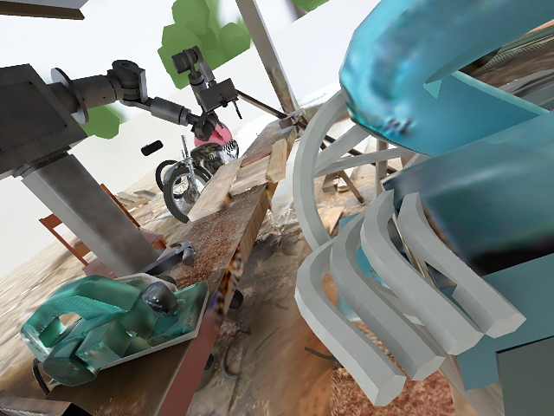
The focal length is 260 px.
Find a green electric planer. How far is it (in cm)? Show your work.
Location: (100, 302)
Endpoints: (99, 275), (134, 358)
Size in pixels = √((134 − 99)² + (358 − 275)²) = 90 px
True size ≈ 15.1 cm
Depth = focal length × true size ÷ size in pixels = 260 × 15.1 ÷ 90 = 43.6 cm
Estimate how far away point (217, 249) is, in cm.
63.7
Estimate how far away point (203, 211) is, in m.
0.857
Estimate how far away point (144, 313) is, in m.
0.437
